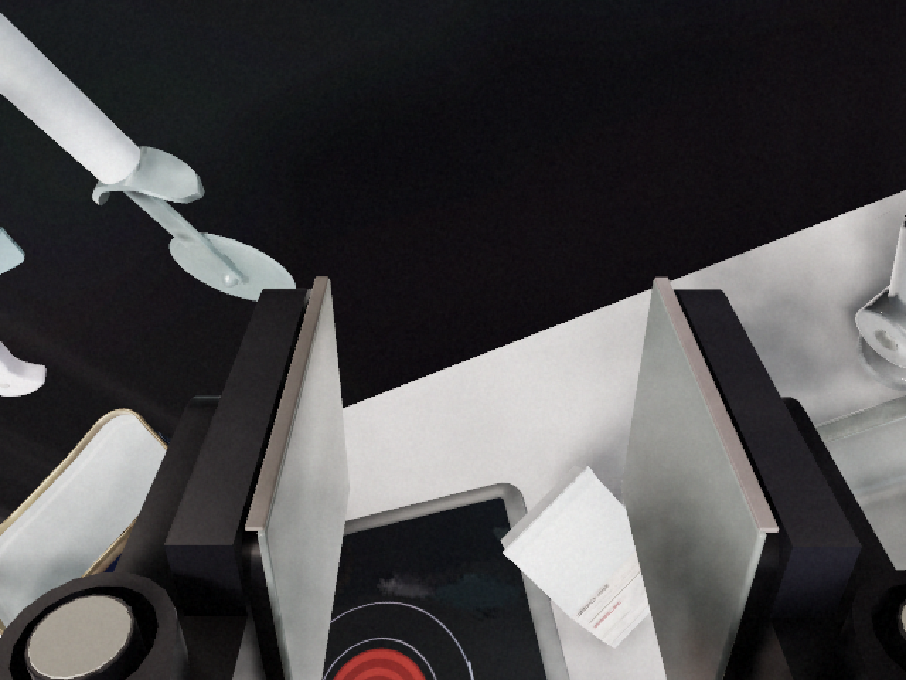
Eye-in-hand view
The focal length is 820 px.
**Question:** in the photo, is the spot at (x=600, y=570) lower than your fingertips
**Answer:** Yes.

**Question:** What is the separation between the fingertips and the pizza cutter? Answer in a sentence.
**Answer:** Right now, the pizza cutter is 6.0 inches from the gripper tips.

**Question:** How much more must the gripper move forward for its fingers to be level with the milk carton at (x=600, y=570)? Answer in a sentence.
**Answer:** To be level with the milk carton, the gripper must still advance 4.0 inches.

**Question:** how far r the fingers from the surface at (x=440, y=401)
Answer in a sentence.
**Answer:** The distance separating the surface at (x=440, y=401) from the fingertips is 12.3 inches.

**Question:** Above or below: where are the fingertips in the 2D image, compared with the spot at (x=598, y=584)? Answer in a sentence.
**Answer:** The fingertips appear above the spot at (x=598, y=584) in the 2D image.

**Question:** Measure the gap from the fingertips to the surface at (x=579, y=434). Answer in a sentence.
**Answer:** The separation between the fingertips and the surface at (x=579, y=434) measures 11.1 inches.

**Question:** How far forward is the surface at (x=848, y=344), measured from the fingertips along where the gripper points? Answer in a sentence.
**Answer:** Measured along the approach axis, the fingertips are short of the surface at (x=848, y=344) by 8.3 inches.

